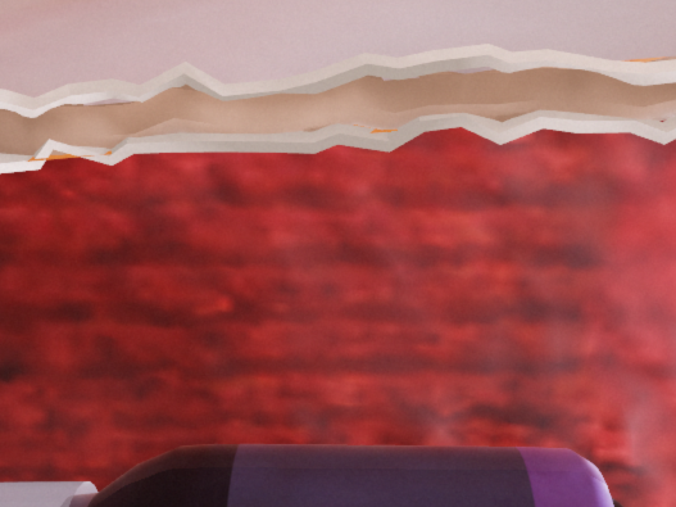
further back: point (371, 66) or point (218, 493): point (218, 493)
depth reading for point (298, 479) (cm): 8
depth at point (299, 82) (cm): 4
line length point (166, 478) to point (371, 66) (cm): 5
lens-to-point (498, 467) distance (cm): 8
